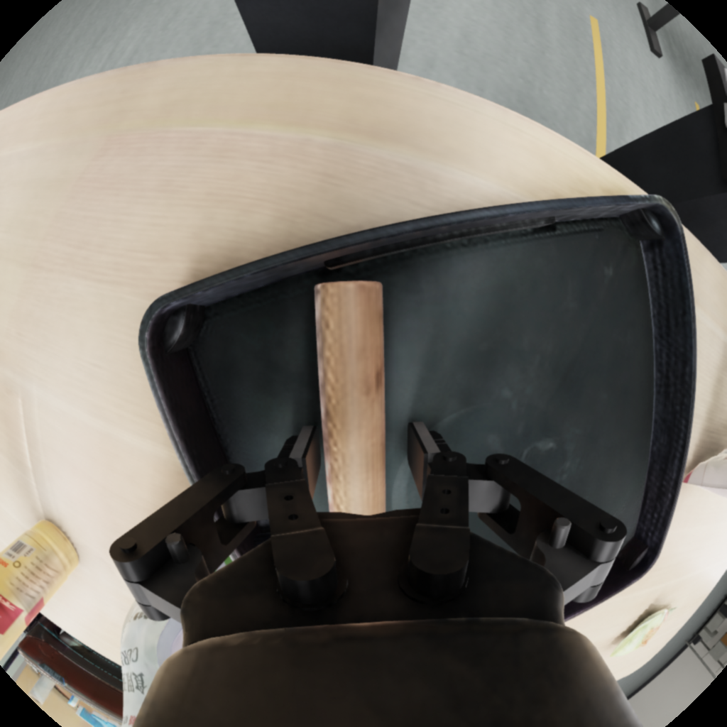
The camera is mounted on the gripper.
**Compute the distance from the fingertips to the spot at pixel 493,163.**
15.8 centimetres in a straight line.

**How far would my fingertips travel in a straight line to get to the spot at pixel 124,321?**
Something like 14.8 centimetres.

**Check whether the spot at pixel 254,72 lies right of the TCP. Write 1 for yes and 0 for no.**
0

